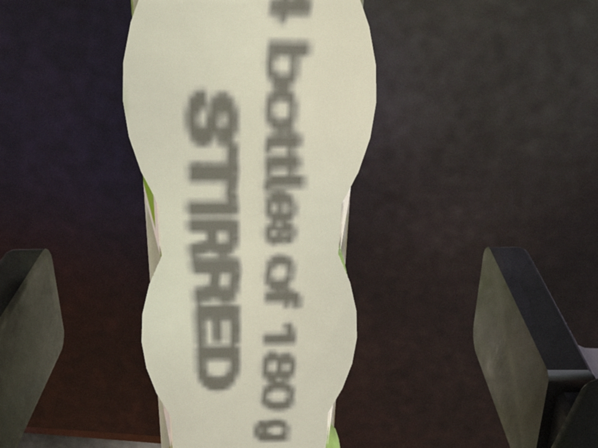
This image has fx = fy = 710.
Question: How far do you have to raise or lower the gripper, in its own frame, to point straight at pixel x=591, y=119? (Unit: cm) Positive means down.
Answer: 1.3

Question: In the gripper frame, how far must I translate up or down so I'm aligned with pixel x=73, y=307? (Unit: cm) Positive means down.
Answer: 9.5

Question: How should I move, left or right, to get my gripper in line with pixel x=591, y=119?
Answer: right

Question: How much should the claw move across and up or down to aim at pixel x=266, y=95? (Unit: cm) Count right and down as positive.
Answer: -0.2, -2.6

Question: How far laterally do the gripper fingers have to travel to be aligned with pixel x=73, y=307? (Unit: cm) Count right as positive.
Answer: -9.0

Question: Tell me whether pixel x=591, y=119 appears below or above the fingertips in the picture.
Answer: above

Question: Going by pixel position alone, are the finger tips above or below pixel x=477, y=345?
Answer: above

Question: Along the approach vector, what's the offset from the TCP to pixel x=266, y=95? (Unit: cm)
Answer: 3.2

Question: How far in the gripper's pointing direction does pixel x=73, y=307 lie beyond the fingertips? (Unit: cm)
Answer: 13.1

